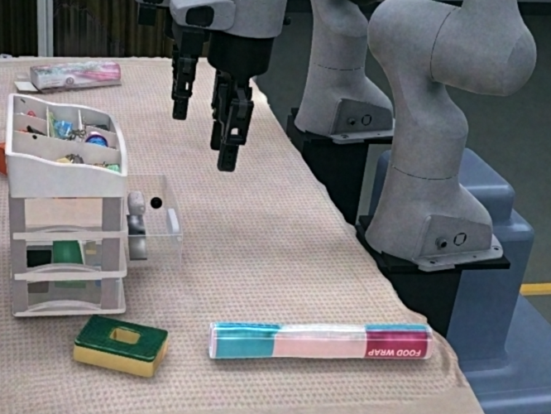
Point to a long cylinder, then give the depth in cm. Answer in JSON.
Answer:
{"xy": [234, 338], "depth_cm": 120.9}

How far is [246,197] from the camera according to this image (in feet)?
5.482

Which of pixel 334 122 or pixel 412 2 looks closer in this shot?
pixel 412 2

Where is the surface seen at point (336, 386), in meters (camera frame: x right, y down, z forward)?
(0.078, 0.230, 1.207)

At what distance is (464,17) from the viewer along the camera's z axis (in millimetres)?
1368

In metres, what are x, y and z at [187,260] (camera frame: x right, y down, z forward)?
(-0.136, 0.082, 1.453)

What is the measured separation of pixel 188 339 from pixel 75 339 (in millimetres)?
161

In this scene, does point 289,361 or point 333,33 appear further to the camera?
point 333,33

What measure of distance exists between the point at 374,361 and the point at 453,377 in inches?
4.16

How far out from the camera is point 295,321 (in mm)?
1332

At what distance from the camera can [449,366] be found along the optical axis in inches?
50.23

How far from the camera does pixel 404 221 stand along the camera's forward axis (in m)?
1.499

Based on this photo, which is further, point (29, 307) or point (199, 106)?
point (199, 106)

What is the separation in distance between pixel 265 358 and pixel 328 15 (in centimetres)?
85.4

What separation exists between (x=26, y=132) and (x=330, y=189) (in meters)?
0.881

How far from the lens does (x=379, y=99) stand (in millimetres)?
1955

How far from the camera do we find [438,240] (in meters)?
1.505

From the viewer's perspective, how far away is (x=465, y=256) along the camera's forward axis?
60.47 inches
